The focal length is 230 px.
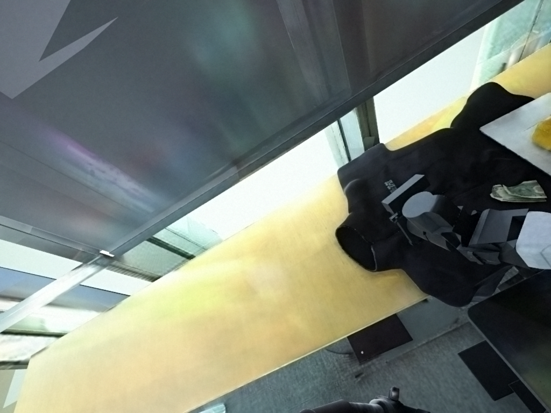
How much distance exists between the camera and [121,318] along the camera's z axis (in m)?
0.927

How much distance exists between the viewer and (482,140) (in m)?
0.655

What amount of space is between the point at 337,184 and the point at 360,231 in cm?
22.7

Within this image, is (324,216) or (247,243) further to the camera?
(247,243)

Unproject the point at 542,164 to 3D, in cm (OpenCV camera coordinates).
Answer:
(63.4, -9.9, 55.9)

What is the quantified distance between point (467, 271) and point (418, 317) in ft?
2.381

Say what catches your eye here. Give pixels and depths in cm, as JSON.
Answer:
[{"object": "green banknote", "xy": [532, 190], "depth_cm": 54.0}]

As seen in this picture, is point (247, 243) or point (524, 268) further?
point (247, 243)

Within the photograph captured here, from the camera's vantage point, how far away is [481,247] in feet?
1.168

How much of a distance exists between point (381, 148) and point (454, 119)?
0.679 ft

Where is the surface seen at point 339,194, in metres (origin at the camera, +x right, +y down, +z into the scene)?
(0.214, -0.039, 0.783)

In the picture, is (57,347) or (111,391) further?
(57,347)

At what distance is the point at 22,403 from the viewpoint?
929 millimetres

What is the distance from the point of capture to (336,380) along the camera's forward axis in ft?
3.634

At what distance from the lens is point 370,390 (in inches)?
40.87

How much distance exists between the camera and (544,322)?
42.4 cm

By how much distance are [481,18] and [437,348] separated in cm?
119.1

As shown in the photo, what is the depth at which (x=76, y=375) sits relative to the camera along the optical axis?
881 mm
